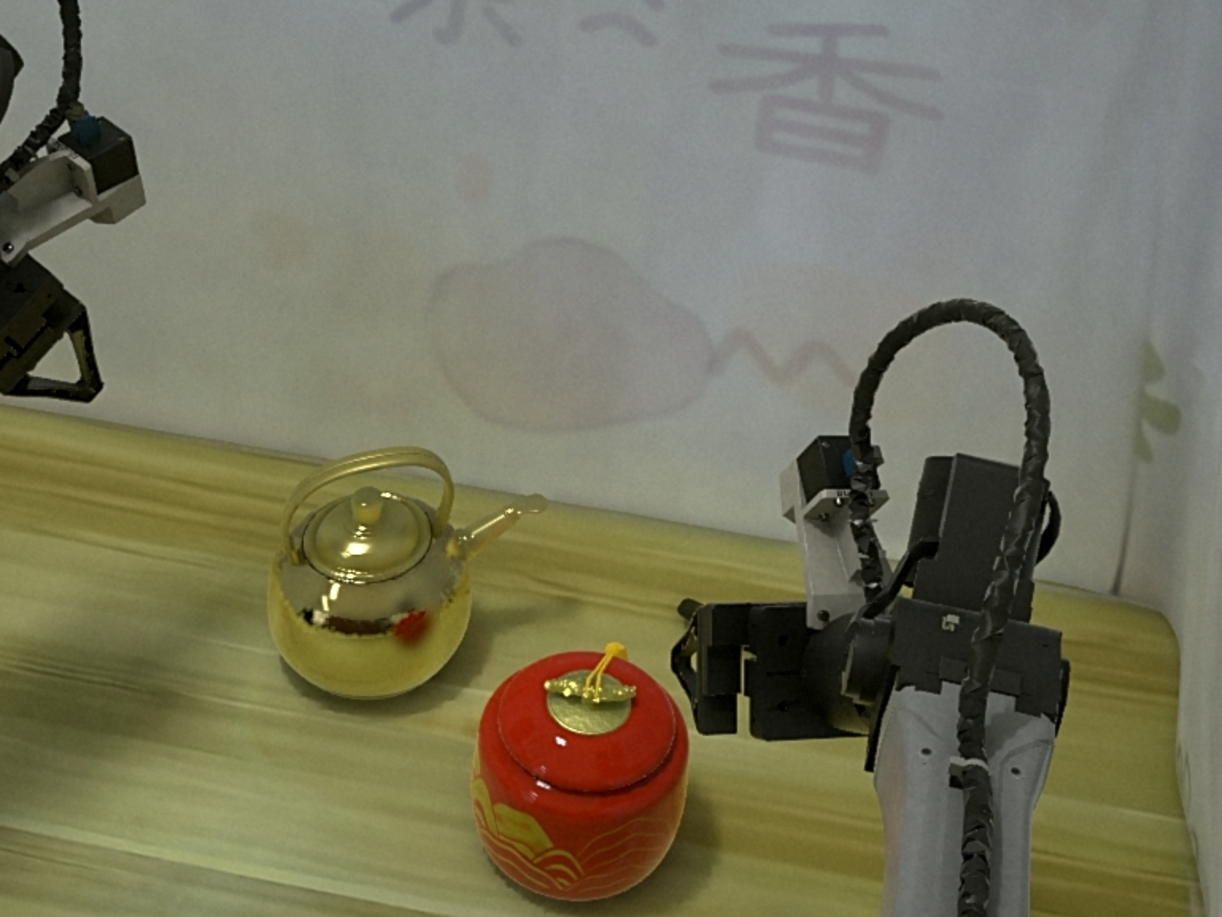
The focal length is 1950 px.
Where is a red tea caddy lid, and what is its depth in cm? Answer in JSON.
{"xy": [596, 714], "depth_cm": 110.6}
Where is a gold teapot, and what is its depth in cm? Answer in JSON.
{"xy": [391, 623], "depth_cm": 119.7}
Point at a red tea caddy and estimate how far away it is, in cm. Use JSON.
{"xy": [582, 844], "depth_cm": 110.1}
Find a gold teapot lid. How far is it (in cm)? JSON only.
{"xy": [345, 545], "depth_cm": 120.1}
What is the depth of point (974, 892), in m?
0.641
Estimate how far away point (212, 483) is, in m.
1.391
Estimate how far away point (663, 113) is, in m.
1.185
